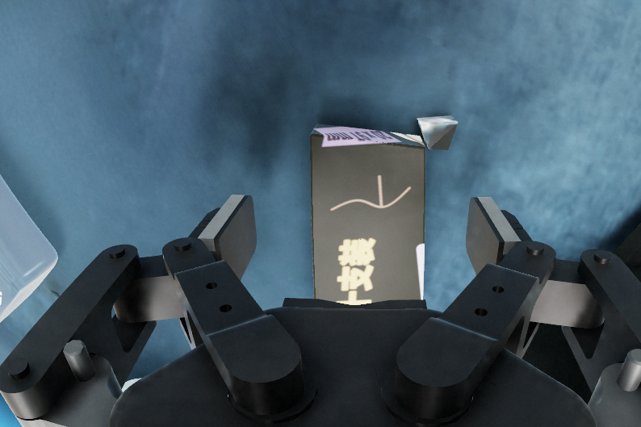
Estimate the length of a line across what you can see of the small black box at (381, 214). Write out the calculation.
Actual span ≈ 4.4 cm
Opposite edges: (311, 214), (425, 214)
Span in pixels = 425 - 311 = 114 px
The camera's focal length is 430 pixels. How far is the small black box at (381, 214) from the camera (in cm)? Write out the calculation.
Depth = focal length · actual span / span in pixels = 430 · 4.4 / 114 = 16.6 cm
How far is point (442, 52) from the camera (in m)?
0.163
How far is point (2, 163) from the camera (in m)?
0.178
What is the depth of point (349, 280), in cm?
17.3
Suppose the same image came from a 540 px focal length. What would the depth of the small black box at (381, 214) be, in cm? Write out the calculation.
Depth = focal length · actual span / span in pixels = 540 · 4.4 / 114 = 20.8 cm
